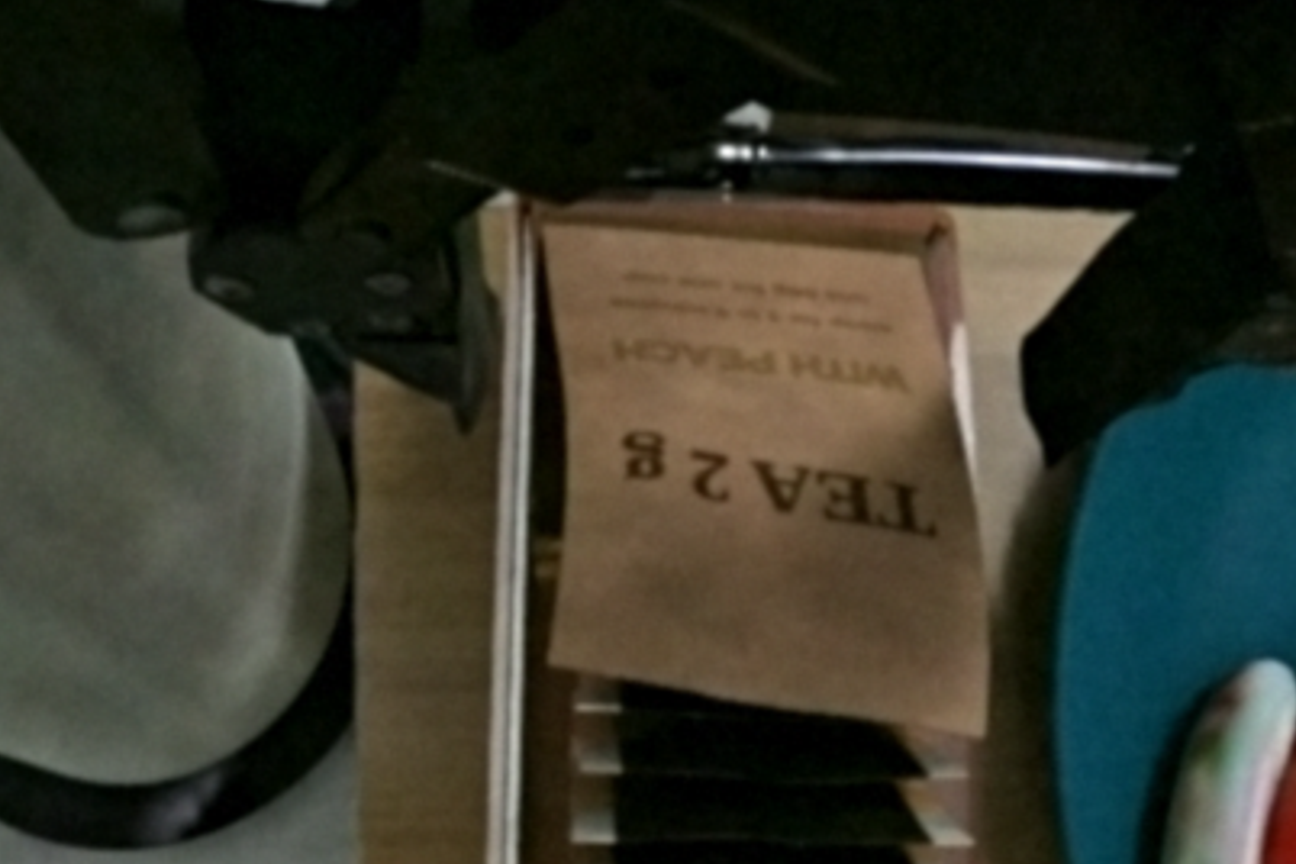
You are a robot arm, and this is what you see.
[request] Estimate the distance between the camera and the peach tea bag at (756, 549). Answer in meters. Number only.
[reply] 0.178
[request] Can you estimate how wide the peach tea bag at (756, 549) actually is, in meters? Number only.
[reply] 0.064
